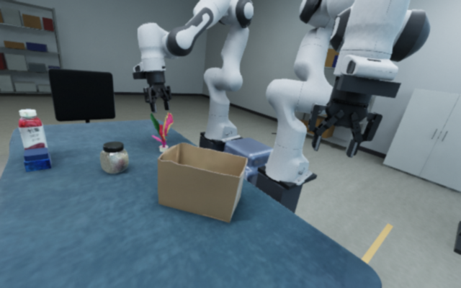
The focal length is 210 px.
Operator: ok so the brown cardboard box at (186, 163) and the colourful feather shuttlecock at (168, 123), which one is further away from the camera in this shot
Robot: The colourful feather shuttlecock is further.
Operator: Tell me the distance from the viewpoint to the blue block at (43, 162). Use mm.
Robot: 715 millimetres.
Operator: Length of the bottle at (35, 133) (longest side)? Use mm.
Robot: Around 111 millimetres long.
Operator: How far off is the bottle at (35, 133) from whoever took this picture? Use mm.
Robot: 726 millimetres or so.
